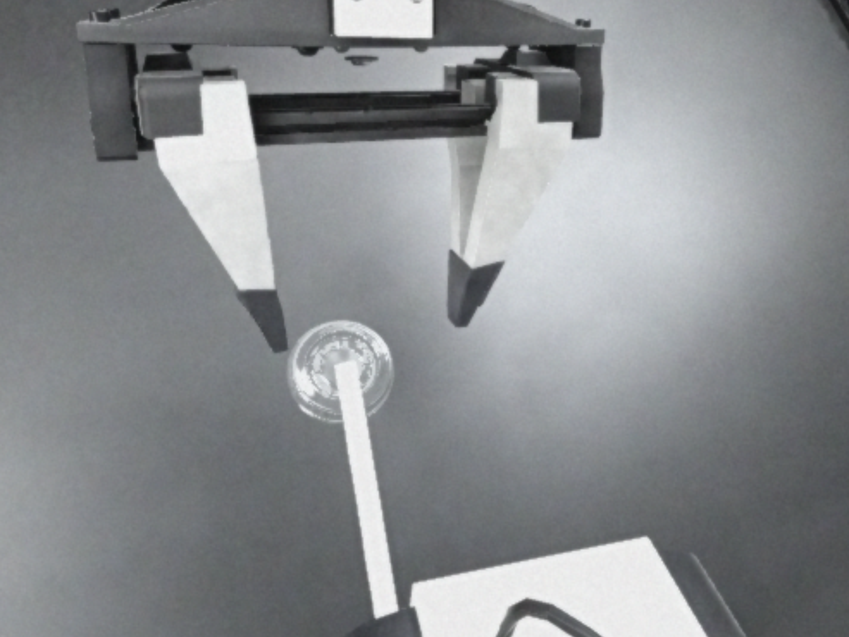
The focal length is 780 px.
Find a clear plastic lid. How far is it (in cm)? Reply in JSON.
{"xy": [348, 369], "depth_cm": 34.5}
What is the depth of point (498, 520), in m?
0.33
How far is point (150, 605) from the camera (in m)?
0.28
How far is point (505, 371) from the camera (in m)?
0.37
